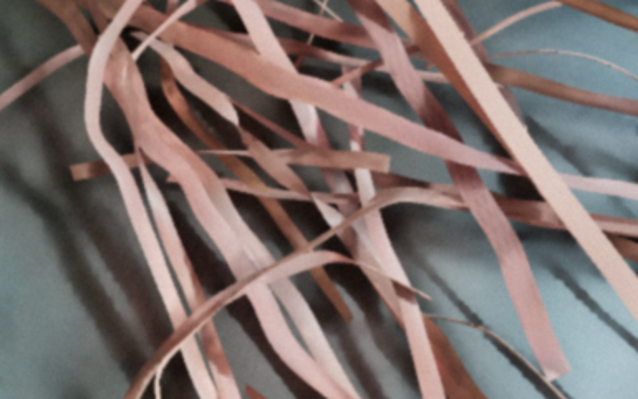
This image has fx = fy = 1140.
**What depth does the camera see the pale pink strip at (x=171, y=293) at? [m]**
0.309

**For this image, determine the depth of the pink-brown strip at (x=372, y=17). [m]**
0.329

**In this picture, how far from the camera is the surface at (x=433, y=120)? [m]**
0.319

